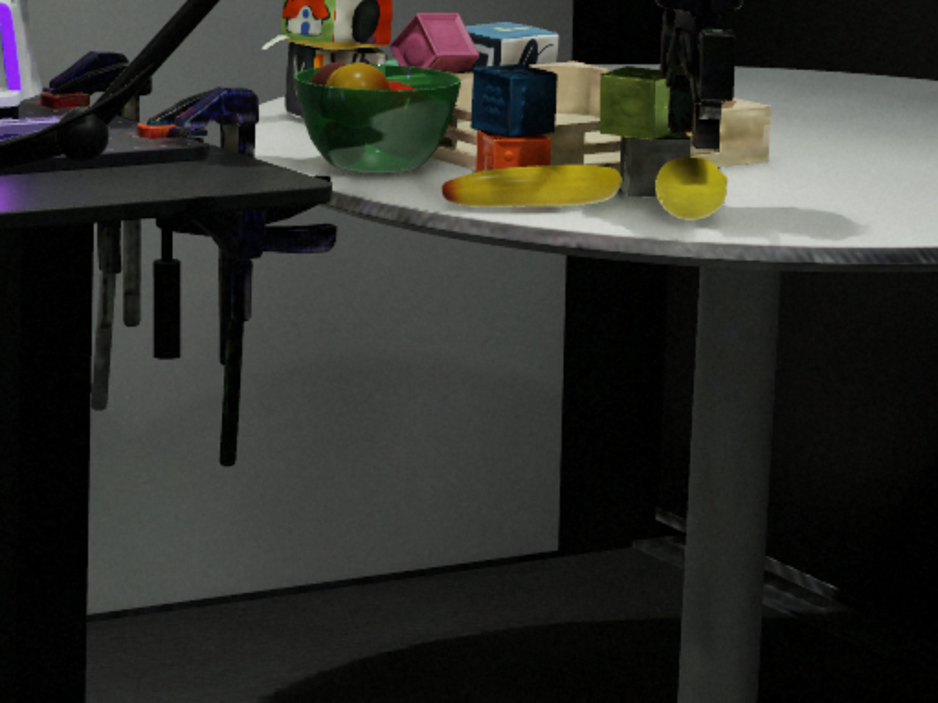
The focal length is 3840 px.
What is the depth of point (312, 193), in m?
3.163
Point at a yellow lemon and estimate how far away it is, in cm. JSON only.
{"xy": [676, 182], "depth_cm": 330.6}
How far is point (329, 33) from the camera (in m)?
3.717
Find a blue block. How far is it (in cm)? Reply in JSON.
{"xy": [503, 112], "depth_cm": 340.5}
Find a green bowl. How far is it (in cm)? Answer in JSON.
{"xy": [377, 129], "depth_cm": 346.7}
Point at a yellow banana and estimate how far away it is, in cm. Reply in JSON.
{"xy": [527, 186], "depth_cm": 334.8}
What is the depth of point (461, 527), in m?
4.859
